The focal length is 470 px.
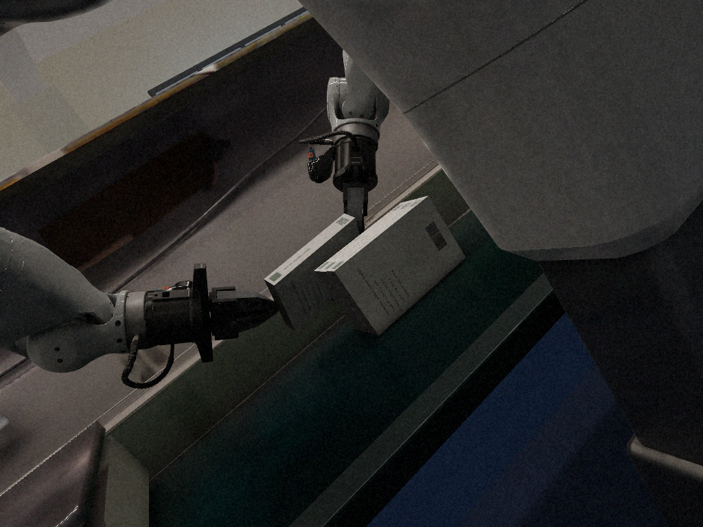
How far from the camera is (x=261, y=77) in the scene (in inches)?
44.21

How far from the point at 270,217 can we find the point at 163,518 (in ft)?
2.406

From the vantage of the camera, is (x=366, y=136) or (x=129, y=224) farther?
(x=129, y=224)

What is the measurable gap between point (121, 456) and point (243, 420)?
0.142m

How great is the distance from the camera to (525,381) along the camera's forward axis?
1.540 metres

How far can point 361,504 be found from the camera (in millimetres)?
358

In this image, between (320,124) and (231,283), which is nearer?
(231,283)

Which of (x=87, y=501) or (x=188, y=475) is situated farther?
(x=188, y=475)

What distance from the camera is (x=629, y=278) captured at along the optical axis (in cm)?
30.4

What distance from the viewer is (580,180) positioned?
0.840 ft

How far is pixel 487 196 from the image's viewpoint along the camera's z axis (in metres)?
0.313

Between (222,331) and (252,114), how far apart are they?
0.647 metres

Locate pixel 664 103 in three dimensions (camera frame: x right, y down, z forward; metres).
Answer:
(0.165, -0.084, 0.249)

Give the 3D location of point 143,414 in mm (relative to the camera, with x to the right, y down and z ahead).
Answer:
(-399, 290, 909)

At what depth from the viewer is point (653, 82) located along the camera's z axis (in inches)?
9.63

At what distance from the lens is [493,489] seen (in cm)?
125.0

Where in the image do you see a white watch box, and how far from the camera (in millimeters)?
(318,270), 611 millimeters

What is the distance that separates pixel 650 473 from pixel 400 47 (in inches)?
15.71
